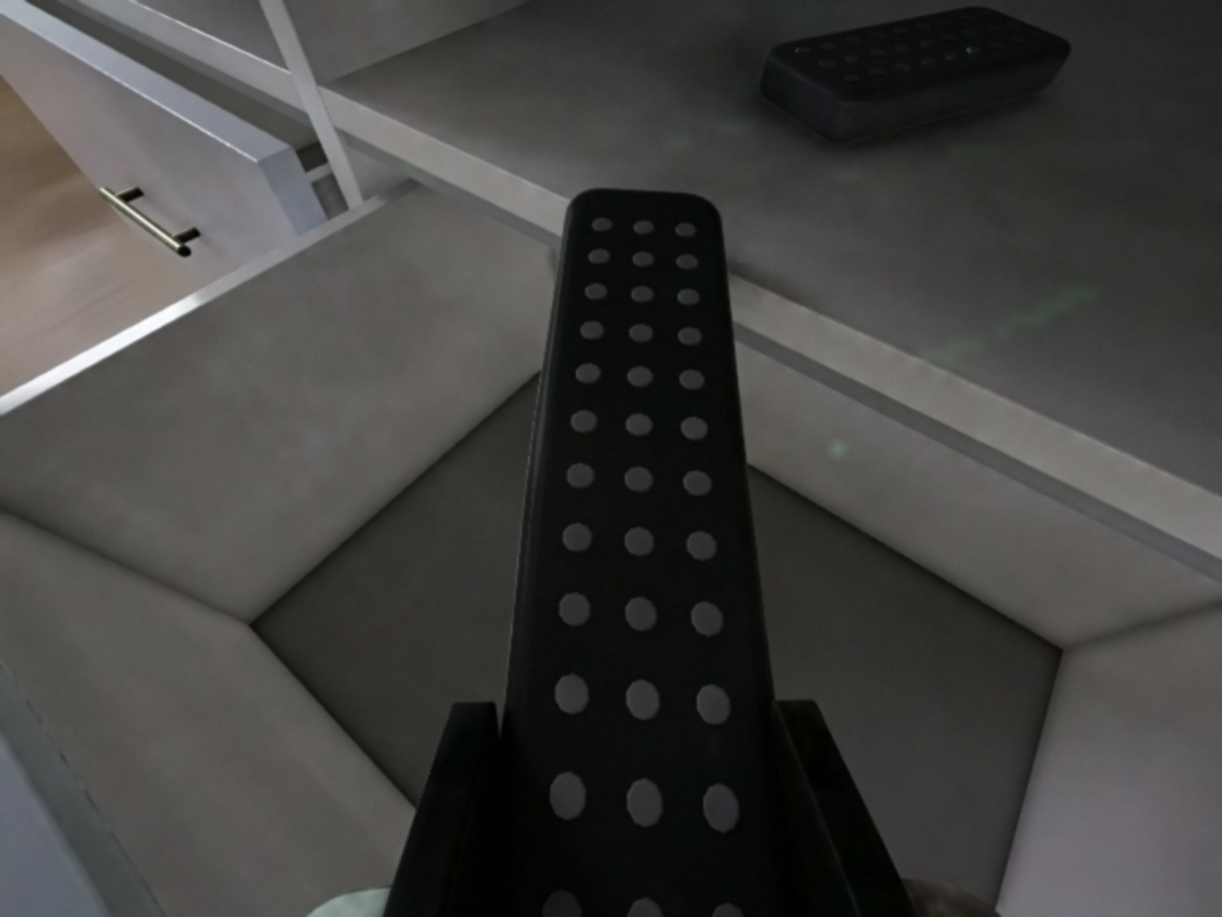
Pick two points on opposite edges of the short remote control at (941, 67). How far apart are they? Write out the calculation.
True size ~ 14.2 cm
Edge pixels: (767, 101), (1068, 43)
Apparent size = sqrt((1068 - 767)**2 + (101 - 43)**2) = 307 px
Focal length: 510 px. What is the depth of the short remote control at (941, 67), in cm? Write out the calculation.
Depth = focal length * true size / apparent size = 510 * 14.2 / 307 = 23.6 cm
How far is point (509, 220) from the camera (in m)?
0.228
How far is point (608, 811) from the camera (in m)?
0.081
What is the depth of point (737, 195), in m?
0.198
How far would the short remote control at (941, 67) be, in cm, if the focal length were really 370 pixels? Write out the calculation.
Depth = focal length * true size / apparent size = 370 * 14.2 / 307 = 17.1 cm
